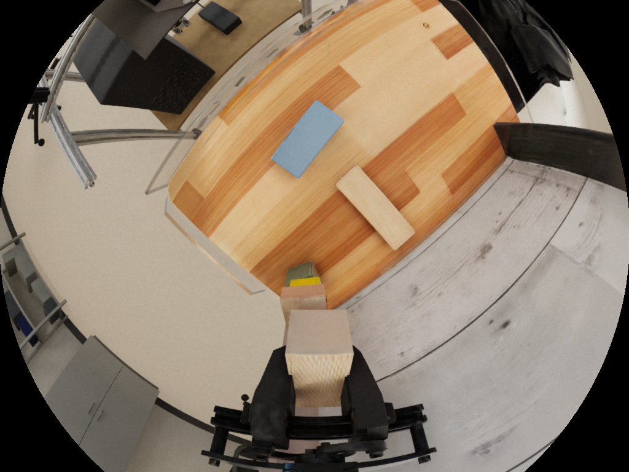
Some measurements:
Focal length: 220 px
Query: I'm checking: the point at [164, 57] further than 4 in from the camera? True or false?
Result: True
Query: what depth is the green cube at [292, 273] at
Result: Maybe 8.8 in.
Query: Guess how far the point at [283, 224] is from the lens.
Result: Looks like 8.6 in.
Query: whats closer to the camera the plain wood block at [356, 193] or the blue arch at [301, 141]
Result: The closer one is the blue arch.
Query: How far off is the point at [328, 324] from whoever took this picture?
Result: Its depth is about 3.8 in.
